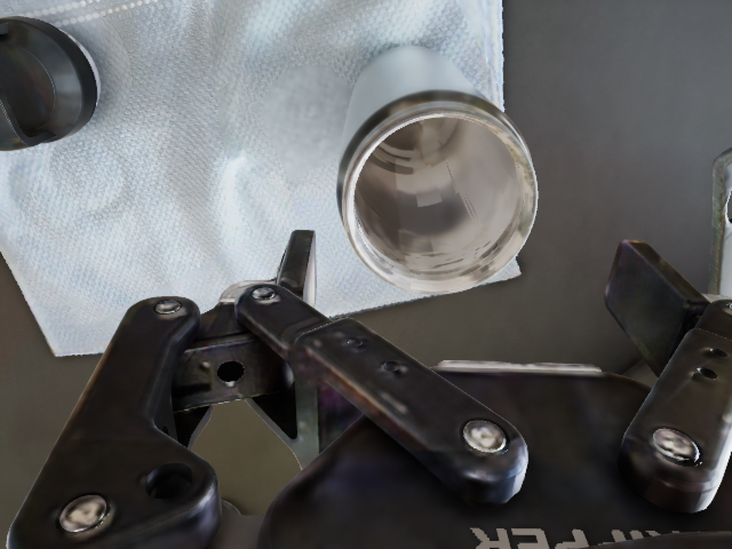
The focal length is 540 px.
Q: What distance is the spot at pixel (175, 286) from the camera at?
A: About 46.5 cm.
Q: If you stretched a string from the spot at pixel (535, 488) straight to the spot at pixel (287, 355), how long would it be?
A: Roughly 4.6 cm.
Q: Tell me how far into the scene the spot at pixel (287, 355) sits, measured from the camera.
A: Somewhere near 9.7 cm.
